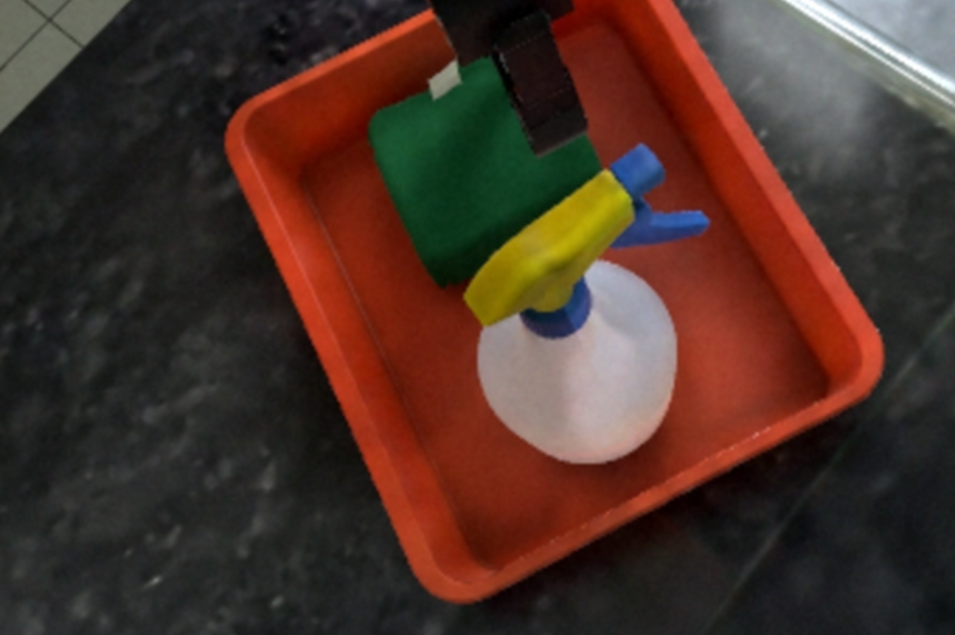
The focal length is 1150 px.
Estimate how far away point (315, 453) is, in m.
0.62
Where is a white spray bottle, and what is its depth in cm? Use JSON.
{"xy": [616, 391], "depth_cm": 53.2}
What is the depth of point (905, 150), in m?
0.63
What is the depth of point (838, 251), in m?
0.62
